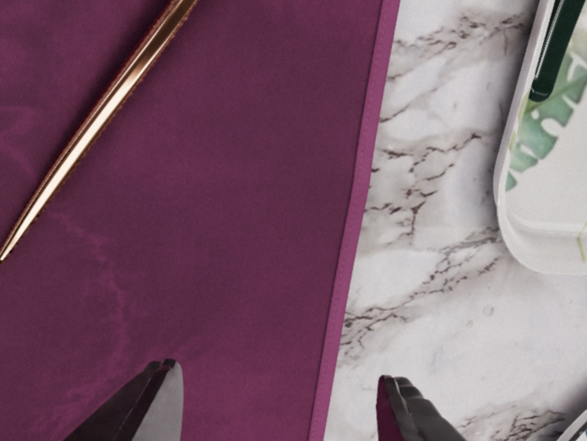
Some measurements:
> Depth estimate for the point at (x=258, y=432), please.
It's 34.1 centimeters away.
> Looking at this photo, what's the depth of the point at (x=357, y=138)?
Its depth is about 32.2 centimeters.
> what depth is the copper fork at (x=115, y=101) at
Maybe 26.4 centimeters.
> farther from camera: the point at (x=505, y=414) or the point at (x=263, y=46)?
The point at (x=505, y=414) is further away.
> What's the range from the camera to the point at (x=200, y=98)?
28.5 centimeters.
> how far between the copper fork at (x=115, y=101) and the point at (x=505, y=414)
Straight line: 26.4 centimeters.
